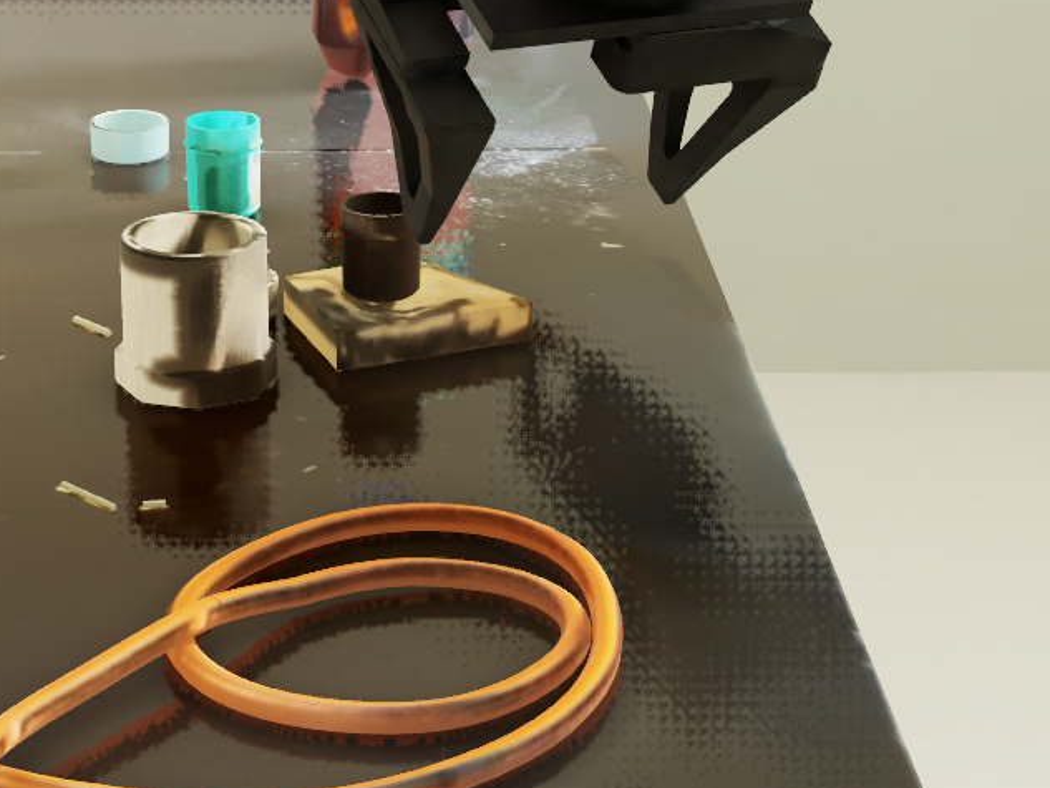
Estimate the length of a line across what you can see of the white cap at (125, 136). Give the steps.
Actual size ≈ 3.7 cm
Edges: (91, 136), (169, 136)
Size in pixels = 169 − 91 = 78 px
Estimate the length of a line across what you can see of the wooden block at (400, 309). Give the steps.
Actual size ≈ 8.4 cm
Edges: (296, 325), (507, 293)
Size in pixels = √((507 − 296)² + (325 − 293)²) = 213 px
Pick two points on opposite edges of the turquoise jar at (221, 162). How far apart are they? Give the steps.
Actual size ≈ 3.2 cm
Edges: (187, 162), (260, 164)
Size in pixels = √((260 − 187)² + (164 − 162)²) = 73 px
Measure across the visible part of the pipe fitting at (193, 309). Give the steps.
Actual size ≈ 5.4 cm
Edges: (123, 309), (268, 309)
Size in pixels = 268 − 123 = 145 px
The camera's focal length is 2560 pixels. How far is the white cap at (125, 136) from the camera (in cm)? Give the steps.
Distance from the camera = focal length × actual size ÷ size in pixels = 2560 × 3.7 ÷ 78 = 121.4 cm
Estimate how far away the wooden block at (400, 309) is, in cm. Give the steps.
Distance from the camera = focal length × actual size ÷ size in pixels = 2560 × 8.4 ÷ 213 = 101.0 cm
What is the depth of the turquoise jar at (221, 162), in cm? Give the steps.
Distance from the camera = focal length × actual size ÷ size in pixels = 2560 × 3.2 ÷ 73 = 112.2 cm
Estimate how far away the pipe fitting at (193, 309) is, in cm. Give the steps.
Distance from the camera = focal length × actual size ÷ size in pixels = 2560 × 5.4 ÷ 145 = 95.3 cm
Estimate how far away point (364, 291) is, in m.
1.001
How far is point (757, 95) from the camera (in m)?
0.764
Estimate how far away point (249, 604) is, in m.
0.767
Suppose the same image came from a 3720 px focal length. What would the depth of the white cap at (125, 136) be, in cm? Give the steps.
Distance from the camera = focal length × actual size ÷ size in pixels = 3720 × 3.7 ÷ 78 = 176.5 cm
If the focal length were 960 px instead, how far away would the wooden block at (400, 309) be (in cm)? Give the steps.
Distance from the camera = focal length × actual size ÷ size in pixels = 960 × 8.4 ÷ 213 = 37.9 cm
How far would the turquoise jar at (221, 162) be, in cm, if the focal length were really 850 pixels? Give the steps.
Distance from the camera = focal length × actual size ÷ size in pixels = 850 × 3.2 ÷ 73 = 37.3 cm
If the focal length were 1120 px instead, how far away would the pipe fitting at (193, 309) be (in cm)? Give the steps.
Distance from the camera = focal length × actual size ÷ size in pixels = 1120 × 5.4 ÷ 145 = 41.7 cm
